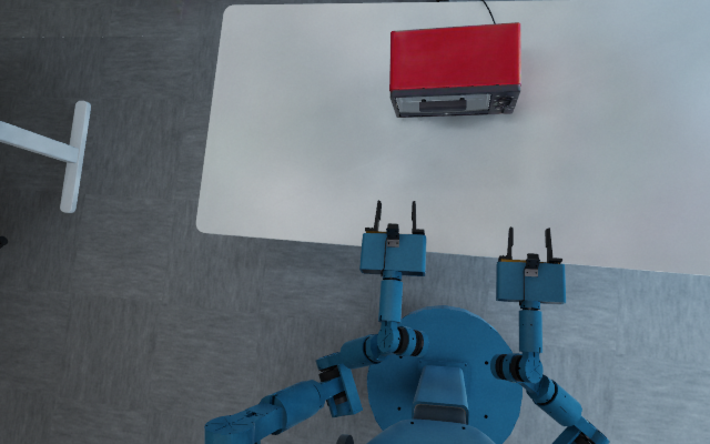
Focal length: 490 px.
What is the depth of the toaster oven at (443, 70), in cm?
122.9
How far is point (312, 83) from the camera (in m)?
1.546
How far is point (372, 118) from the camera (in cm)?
149.6
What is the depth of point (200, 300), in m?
2.307
